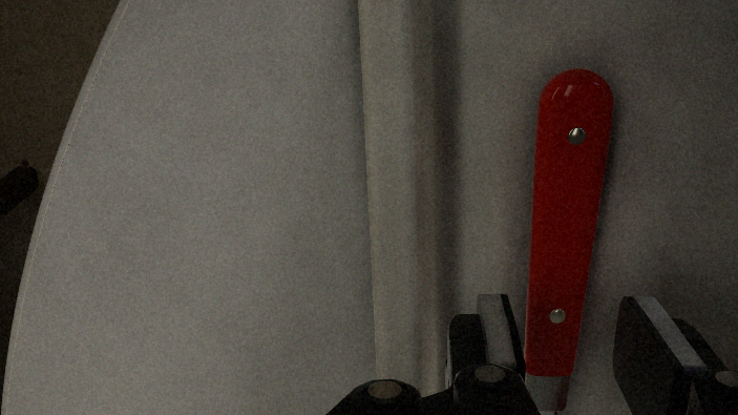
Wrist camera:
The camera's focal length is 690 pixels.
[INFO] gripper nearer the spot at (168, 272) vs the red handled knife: the red handled knife
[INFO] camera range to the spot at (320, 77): 188 mm
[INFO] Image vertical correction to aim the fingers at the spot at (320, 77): up
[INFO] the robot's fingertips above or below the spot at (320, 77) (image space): below
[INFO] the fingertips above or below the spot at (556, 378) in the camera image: above
